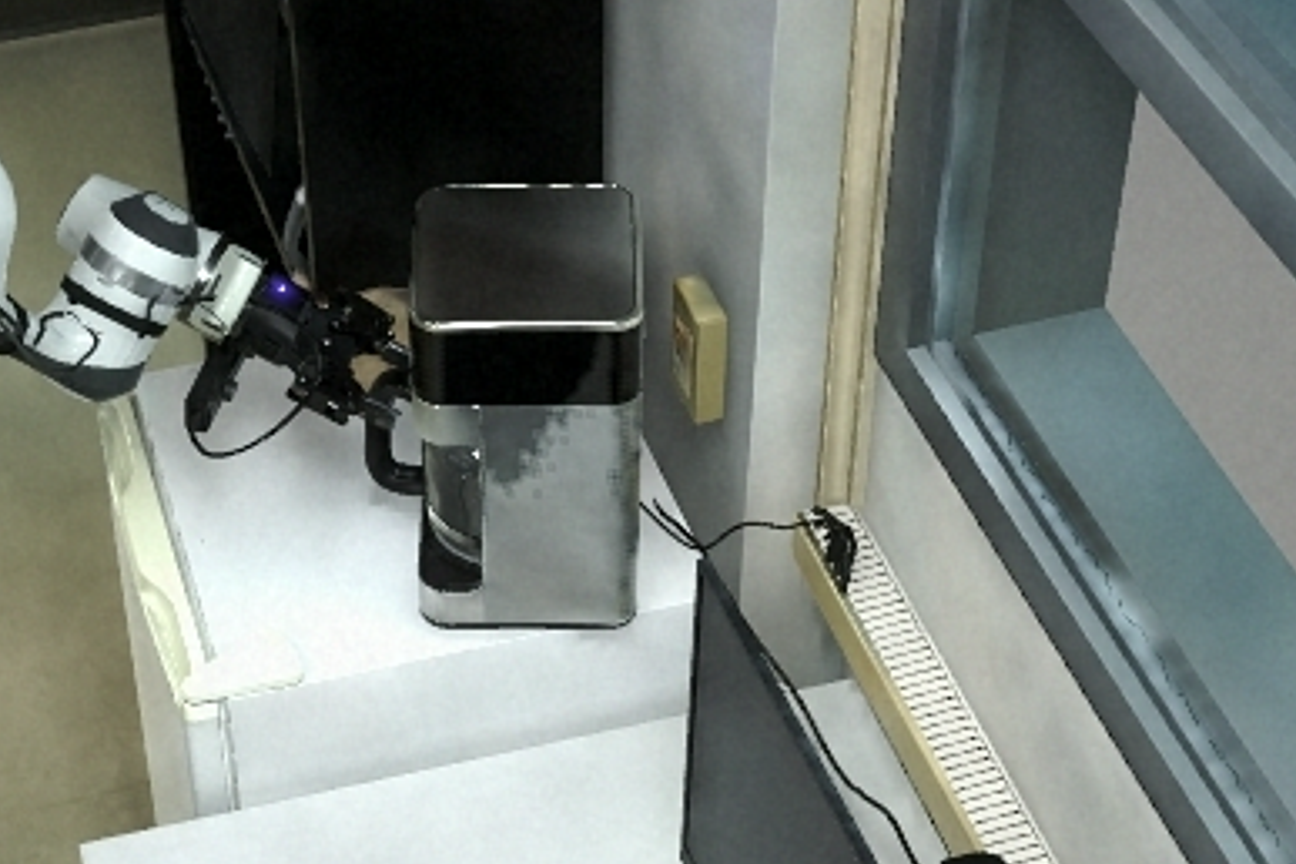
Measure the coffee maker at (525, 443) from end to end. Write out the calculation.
True size ~ 40.8 cm
Edges: (525, 185), (525, 628)
Size in the image = 628 - 185 = 443 px
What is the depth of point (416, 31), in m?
2.681
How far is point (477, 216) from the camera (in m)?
2.416
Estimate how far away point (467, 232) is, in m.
2.399
